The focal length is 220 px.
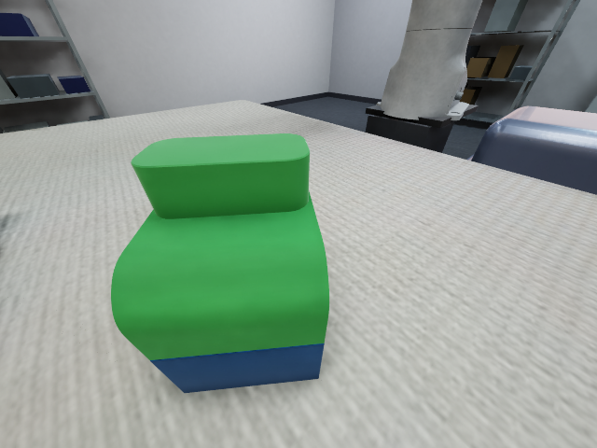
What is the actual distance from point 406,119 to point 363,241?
1.350 feet

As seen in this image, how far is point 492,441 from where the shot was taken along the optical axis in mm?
89

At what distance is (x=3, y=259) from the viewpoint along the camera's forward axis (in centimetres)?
16.5

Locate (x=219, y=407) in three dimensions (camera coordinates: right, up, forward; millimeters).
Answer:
(-35, -80, 96)

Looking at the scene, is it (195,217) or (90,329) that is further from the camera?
(90,329)

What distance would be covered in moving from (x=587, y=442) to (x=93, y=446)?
0.640 feet

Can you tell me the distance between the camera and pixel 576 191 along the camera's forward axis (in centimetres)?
23.9

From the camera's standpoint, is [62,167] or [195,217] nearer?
[195,217]

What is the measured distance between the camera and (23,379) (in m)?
0.10

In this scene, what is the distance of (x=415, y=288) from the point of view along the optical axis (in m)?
0.14

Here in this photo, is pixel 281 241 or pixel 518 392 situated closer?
pixel 281 241

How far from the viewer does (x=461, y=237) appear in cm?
18.3

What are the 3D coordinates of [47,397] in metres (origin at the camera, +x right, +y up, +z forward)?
(-0.115, -0.079, 0.099)

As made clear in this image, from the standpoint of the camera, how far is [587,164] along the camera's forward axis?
1.178 feet

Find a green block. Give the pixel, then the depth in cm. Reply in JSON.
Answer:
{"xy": [213, 272], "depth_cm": 6.5}

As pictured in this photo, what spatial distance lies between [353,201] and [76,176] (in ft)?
1.12

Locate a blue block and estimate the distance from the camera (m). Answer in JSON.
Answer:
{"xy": [203, 371], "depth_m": 0.087}

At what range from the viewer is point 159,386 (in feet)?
0.34

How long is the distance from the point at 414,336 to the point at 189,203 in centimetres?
13.0
